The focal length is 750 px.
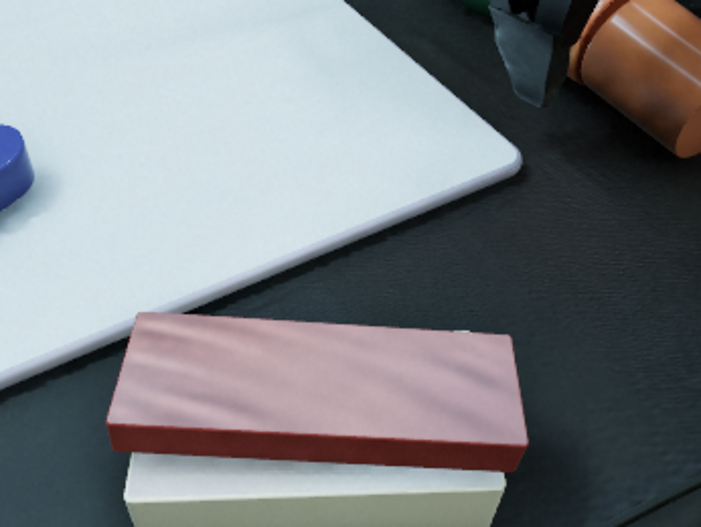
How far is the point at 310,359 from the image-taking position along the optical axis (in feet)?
0.476

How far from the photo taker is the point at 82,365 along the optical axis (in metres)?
0.179

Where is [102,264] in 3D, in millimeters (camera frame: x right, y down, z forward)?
(-64, 0, 191)

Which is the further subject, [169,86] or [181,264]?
[169,86]

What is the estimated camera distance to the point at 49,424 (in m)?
0.169

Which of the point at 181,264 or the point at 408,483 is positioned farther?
the point at 181,264

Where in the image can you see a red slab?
(304, 380)

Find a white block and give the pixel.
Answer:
[387, 503]

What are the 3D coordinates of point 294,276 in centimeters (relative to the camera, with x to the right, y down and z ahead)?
(-1.5, 0.3, 19.9)

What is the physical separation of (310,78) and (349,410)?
142mm

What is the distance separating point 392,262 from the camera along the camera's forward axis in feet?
0.669

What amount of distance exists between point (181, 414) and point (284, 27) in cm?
17.5

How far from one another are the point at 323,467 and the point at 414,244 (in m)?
0.082

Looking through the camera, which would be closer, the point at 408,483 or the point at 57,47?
the point at 408,483

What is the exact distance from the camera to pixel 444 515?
0.489 feet

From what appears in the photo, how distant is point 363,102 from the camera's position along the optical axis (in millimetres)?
241

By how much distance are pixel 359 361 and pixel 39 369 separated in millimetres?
78

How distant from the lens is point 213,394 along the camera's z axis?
5.48 inches

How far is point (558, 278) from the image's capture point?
0.666ft
